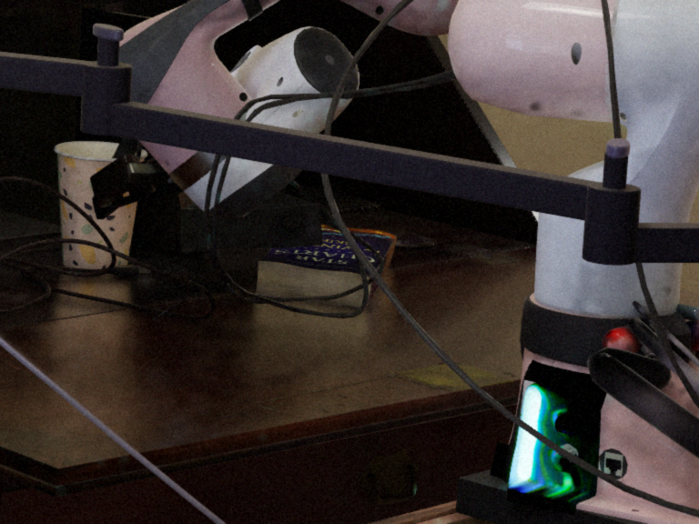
Point 566,507 is how far from point 446,31, in cm? A rough figure will do. Write numbers in words. fifty-three centimetres
closer to camera: point 566,507 or point 87,140? point 566,507
i need the depth for point 446,31
In cm, please. A rough figure will do. Write numbers in words. three hundred three centimetres
